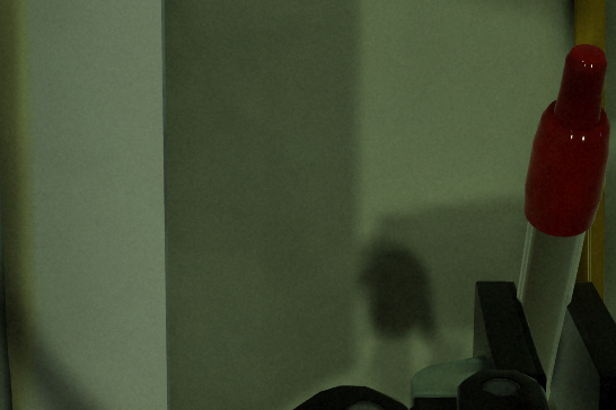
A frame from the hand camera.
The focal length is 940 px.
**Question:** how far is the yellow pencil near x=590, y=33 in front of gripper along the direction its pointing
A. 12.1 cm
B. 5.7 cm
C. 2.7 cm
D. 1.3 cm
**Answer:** B.

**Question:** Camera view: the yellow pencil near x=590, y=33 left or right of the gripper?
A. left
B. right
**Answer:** B.

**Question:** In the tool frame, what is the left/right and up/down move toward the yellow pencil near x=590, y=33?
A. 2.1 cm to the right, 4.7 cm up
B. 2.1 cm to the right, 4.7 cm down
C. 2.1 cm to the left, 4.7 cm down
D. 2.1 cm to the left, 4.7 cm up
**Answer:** A.

